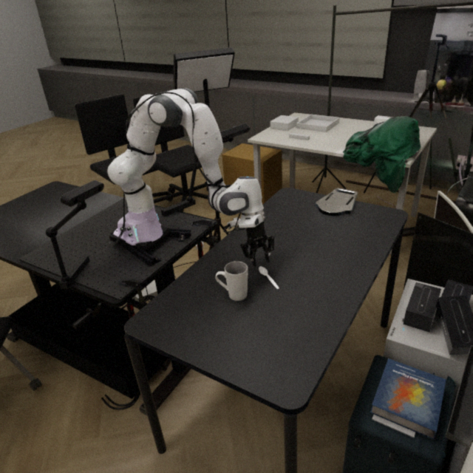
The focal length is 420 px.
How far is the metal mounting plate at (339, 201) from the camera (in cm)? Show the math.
True size ≈ 18.8 cm
Edge pixels: (317, 201), (354, 201)
Size in the image = 354 - 317 = 37 px
Depth = focal length × true size / size in the image = 420 × 18.8 / 37 = 213.4 cm
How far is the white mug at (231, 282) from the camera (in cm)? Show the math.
True size ≈ 14.1 cm
Edge pixels: (231, 261), (231, 299)
Size in the image = 299 - 261 = 38 px
Depth = focal length × true size / size in the image = 420 × 14.1 / 38 = 155.8 cm
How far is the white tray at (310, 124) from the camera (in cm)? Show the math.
True size ≈ 29.0 cm
Edge pixels: (300, 121), (336, 125)
Size in the image = √((336 - 300)² + (125 - 121)²) = 36 px
Depth = focal length × true size / size in the image = 420 × 29.0 / 36 = 338.3 cm
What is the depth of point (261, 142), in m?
3.14
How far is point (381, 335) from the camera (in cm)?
237.2
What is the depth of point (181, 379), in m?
2.17
